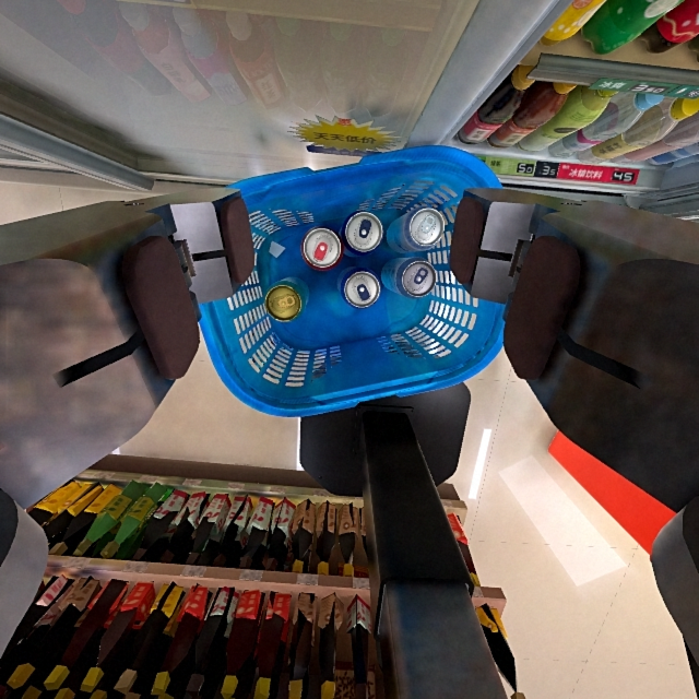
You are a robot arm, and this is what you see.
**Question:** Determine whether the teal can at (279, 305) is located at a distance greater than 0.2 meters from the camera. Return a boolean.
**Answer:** true

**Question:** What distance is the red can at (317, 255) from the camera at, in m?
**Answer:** 0.463

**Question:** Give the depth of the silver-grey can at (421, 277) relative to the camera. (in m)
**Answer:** 0.484

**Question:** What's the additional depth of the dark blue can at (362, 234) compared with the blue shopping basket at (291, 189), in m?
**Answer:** 0.086

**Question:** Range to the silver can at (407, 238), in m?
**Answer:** 0.481

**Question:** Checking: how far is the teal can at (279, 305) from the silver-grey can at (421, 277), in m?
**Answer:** 0.225

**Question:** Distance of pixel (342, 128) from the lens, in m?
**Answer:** 0.340

